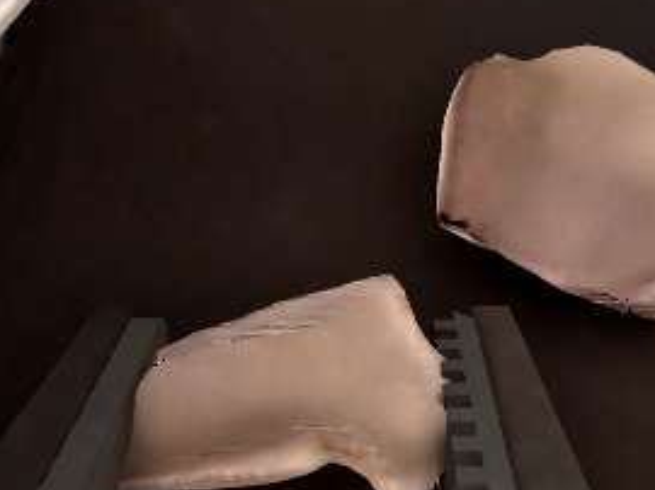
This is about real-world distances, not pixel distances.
I want to know how far the spot at (413, 413) is from the spot at (8, 268). Tell me briefly.

Close to 6.3 cm.

I want to know how far the dumpling at (352, 340) is from the spot at (452, 474). Tell me briefly.

Close to 1.5 cm.

I want to know how far the spot at (389, 156) is from the spot at (406, 54). Tell me briefly.

Close to 1.7 cm.

I want to know how far the spot at (260, 73) is from the spot at (229, 457). Tell me briefly.

Close to 7.1 cm.

The spot at (389, 156) — depth? Tell me briefly.

Estimated at 12.3 cm.

How far back from the lens is the spot at (406, 54)? Tell me briefly.

About 13.2 cm.

